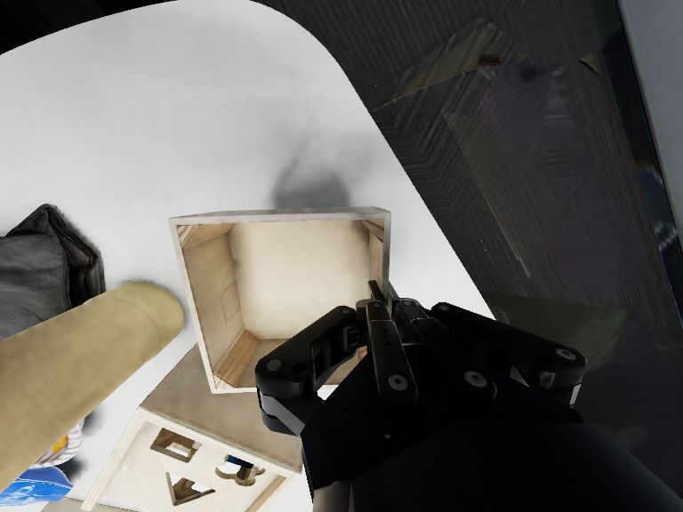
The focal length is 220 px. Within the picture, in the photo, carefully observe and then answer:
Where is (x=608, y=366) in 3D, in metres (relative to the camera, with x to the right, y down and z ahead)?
(1.569, 0.650, 1.277)

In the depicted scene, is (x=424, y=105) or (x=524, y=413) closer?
(x=524, y=413)

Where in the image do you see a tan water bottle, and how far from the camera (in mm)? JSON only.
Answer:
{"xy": [69, 353], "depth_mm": 176}

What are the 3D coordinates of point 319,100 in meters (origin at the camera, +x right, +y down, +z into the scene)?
(-0.023, -0.162, 0.226)

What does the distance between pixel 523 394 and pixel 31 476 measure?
0.637 m

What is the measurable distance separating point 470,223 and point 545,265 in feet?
1.520

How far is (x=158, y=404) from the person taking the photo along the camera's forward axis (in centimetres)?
16.5

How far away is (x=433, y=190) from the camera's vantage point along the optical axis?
96.8cm

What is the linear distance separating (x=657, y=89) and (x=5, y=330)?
1.737m

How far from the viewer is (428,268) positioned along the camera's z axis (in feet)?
0.927

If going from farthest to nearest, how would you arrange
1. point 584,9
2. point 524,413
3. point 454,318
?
point 584,9
point 454,318
point 524,413

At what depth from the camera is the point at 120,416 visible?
343mm

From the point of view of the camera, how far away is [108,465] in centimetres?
17.3

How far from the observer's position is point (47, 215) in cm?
24.1

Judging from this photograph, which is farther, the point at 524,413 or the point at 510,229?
the point at 510,229

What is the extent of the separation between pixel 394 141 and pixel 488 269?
76.9 cm

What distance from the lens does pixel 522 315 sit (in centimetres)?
116.3

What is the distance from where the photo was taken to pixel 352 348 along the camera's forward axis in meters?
0.118
